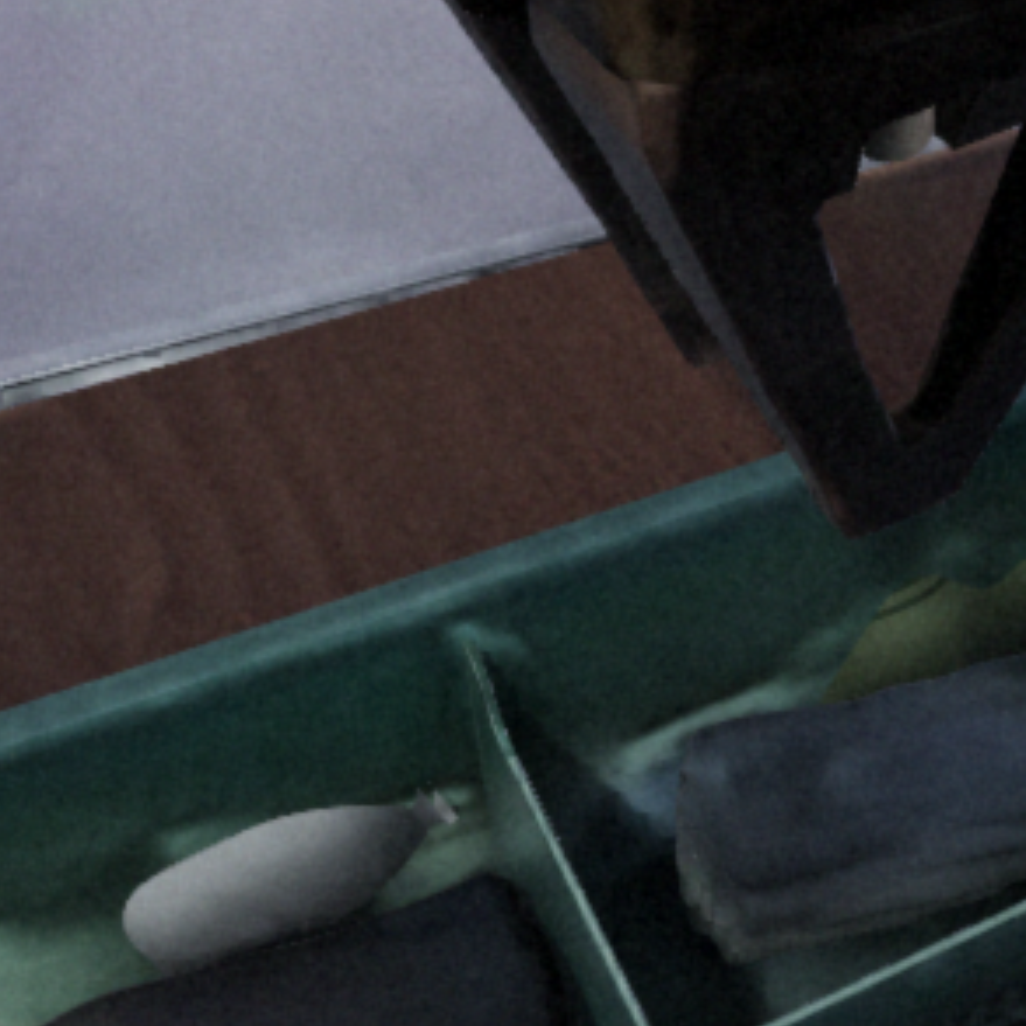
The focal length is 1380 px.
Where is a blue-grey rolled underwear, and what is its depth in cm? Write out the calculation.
Position in the image: (989, 740)
Endpoints: (869, 623), (968, 903)
Size in pixels = sqrt((968 - 869)^2 + (903 - 623)^2) = 297 px
True size ≈ 4.6 cm
Depth = focal length * true size / size in pixels = 1380 * 4.6 / 297 = 21.4 cm
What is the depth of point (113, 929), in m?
0.183
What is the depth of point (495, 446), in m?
0.305
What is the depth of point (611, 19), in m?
0.088
